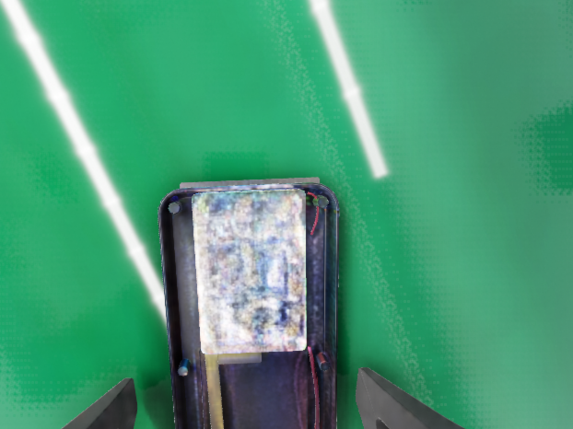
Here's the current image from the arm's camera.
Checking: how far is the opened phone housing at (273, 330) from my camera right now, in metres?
0.097
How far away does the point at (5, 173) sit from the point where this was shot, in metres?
0.084
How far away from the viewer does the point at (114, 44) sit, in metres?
0.087
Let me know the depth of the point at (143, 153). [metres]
0.092
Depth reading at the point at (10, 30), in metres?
0.081
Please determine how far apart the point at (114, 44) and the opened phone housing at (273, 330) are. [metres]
0.103
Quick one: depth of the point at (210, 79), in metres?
0.094
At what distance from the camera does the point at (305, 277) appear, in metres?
0.097
